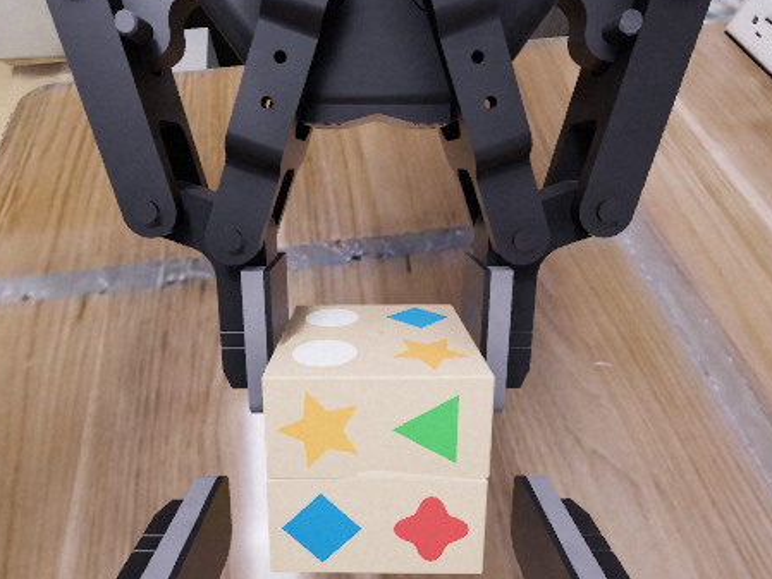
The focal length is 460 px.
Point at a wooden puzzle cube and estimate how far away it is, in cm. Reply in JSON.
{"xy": [406, 461], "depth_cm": 9.9}
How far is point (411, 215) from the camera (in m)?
0.326
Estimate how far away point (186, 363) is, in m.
0.265
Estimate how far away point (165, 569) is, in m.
0.086
